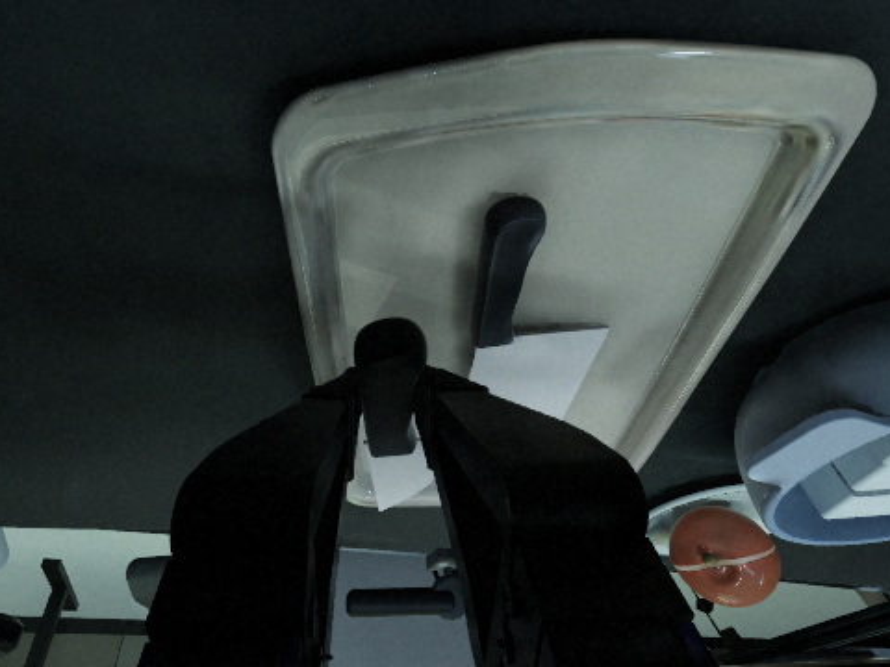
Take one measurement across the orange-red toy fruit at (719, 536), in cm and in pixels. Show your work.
True span ≈ 3.1 cm
Endpoints: (715, 506), (723, 564)
Span in pixels = sqrt((723 - 715)^2 + (564 - 506)^2) = 59 px
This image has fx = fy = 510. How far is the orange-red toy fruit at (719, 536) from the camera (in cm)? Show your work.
Distance from the camera = focal length * true span / span in pixels = 510 * 3.1 / 59 = 26.8 cm
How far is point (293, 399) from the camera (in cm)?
22.2
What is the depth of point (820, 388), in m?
0.175
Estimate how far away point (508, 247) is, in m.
0.148
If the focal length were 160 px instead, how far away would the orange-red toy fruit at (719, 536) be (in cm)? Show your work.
Distance from the camera = focal length * true span / span in pixels = 160 * 3.1 / 59 = 8.4 cm
